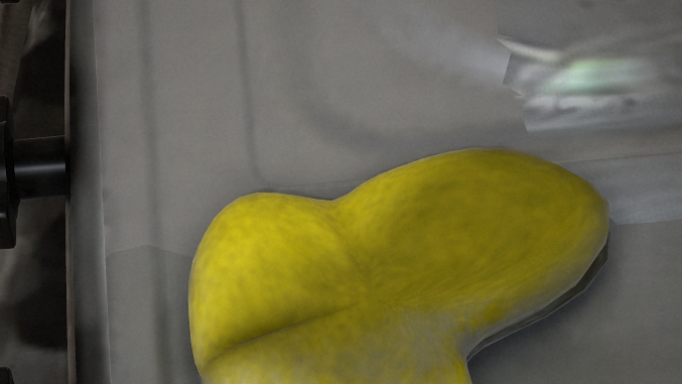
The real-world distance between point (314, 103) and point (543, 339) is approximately 0.090 m.
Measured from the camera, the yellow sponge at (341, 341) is 0.518 m away.
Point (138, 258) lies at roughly 0.551 m from the camera.
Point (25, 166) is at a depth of 0.616 m.
